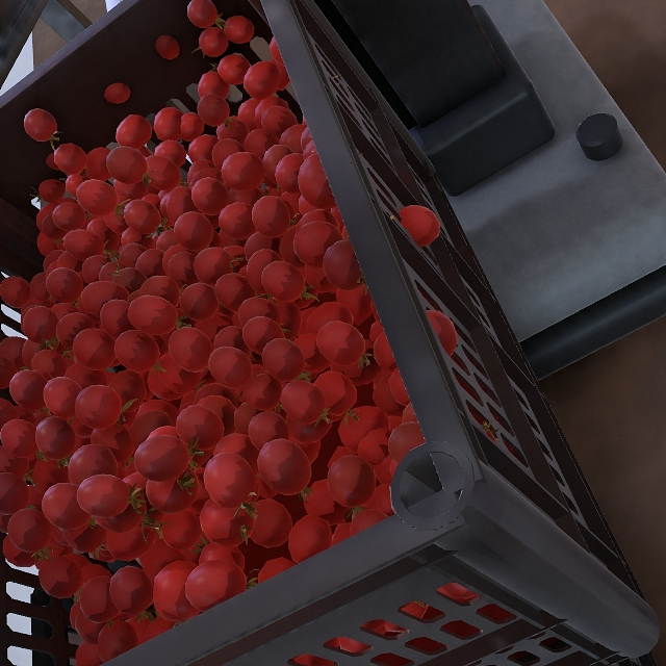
What distance separates the point at (342, 242) from the camera? Roughly is fine.
=> About 19 inches
closer to camera: the point at (524, 59) or the point at (340, 643)?
=> The point at (340, 643)
Which is at a greater distance from the camera, the point at (2, 603) or the point at (285, 83)?
=> The point at (285, 83)
Distance of the point at (220, 536) from the lens? Roughly is fine.
=> About 18 inches
Need depth of the point at (101, 144) from the camera. Roughly is fine.
=> About 28 inches
Estimate the true distance between the point at (2, 603) and the point at (342, 242). Roughly is fine.
=> About 12 inches
